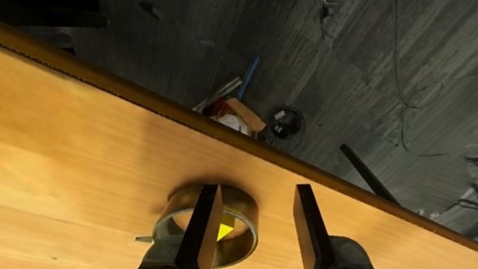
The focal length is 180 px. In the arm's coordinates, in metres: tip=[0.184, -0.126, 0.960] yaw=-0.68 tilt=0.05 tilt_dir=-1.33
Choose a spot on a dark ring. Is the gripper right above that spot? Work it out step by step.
Dark ring: at (233, 196)
Where the gripper would land: (251, 47)
Gap right in the picture ≈ -0.018 m
Gap up in the picture ≈ -0.038 m
Picture right, in the arm's axes = (cos(yaw), sin(yaw)) = (cos(-0.68), sin(-0.68)) = (0.778, -0.629)
Picture up, in the arm's axes = (-sin(yaw), cos(yaw)) = (0.629, 0.778)
Move = gap right × picture right + gap up × picture up = -0.018 × (0.778, -0.629) + (-0.038) × (0.629, 0.778) = (-0.038, -0.018) m
Goal = tip + move = (0.184, -0.126) + (-0.038, -0.018) = (0.146, -0.144) m
Distance to move = √((-0.038)² + (-0.018)²) = 0.042 m
Lined up (within 0.02 m)? 0.042 ≥ 0.02, so no
